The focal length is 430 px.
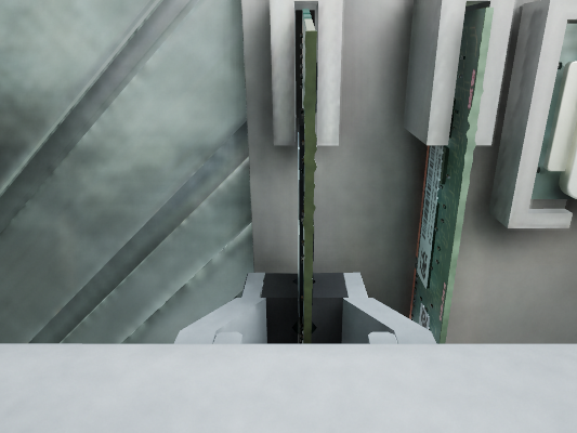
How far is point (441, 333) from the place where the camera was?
0.114 metres

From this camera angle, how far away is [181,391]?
0.214 feet

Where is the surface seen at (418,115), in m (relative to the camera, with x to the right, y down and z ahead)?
(0.033, -0.025, 0.108)

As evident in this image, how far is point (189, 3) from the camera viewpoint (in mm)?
131

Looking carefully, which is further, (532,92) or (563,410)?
(532,92)

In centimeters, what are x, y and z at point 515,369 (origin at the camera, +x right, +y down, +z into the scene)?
(3.6, 2.4, 6.8)

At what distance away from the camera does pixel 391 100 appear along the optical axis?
4.77 inches

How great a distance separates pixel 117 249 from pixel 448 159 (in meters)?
0.110

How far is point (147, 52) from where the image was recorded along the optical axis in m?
0.137

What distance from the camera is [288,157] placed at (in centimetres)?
12.8

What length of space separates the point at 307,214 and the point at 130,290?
0.319 ft

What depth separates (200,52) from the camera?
125mm

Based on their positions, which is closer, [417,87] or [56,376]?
[56,376]

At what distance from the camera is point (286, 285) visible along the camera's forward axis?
11.6cm

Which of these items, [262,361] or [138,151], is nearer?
[262,361]

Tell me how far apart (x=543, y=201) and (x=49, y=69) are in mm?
147

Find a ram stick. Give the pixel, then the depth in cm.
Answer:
(310, 71), 6.9 cm

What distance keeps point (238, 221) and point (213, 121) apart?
3.3cm
